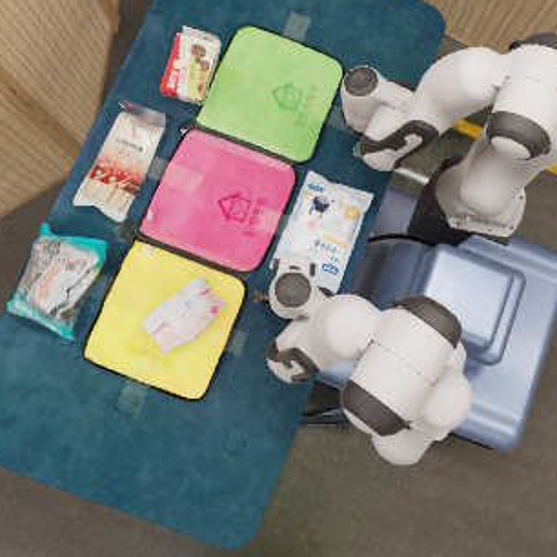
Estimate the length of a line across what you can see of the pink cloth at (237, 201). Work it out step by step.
True span ≈ 34.7 cm
Edge pixels: (150, 167), (287, 221)
Span in the image = sqrt((287 - 150)^2 + (221 - 167)^2) = 147 px
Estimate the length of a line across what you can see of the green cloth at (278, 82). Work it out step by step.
True span ≈ 30.4 cm
Edge pixels: (218, 60), (334, 103)
Span in the image = sqrt((334 - 218)^2 + (103 - 60)^2) = 124 px
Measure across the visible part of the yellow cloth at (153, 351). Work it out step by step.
True span ≈ 40.2 cm
Edge pixels: (129, 416), (194, 244)
Span in the image = sqrt((194 - 129)^2 + (416 - 244)^2) = 184 px
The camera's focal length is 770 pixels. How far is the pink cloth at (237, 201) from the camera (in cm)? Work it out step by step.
Distance from the camera = focal length * true span / span in the image = 770 * 34.7 / 147 = 181.8 cm
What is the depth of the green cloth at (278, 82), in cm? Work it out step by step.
Distance from the camera = focal length * true span / span in the image = 770 * 30.4 / 124 = 188.8 cm
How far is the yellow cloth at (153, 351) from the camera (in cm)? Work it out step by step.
Distance from the camera = focal length * true span / span in the image = 770 * 40.2 / 184 = 168.2 cm
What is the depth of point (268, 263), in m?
1.804
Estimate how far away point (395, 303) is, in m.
1.160
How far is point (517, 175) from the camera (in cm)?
144.9
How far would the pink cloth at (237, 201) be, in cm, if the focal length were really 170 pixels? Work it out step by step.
Distance from the camera = focal length * true span / span in the image = 170 * 34.7 / 147 = 40.1 cm
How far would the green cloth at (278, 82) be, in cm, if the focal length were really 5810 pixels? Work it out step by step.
Distance from the camera = focal length * true span / span in the image = 5810 * 30.4 / 124 = 1424.4 cm
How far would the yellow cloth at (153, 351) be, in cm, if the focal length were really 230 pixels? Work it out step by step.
Distance from the camera = focal length * true span / span in the image = 230 * 40.2 / 184 = 50.2 cm
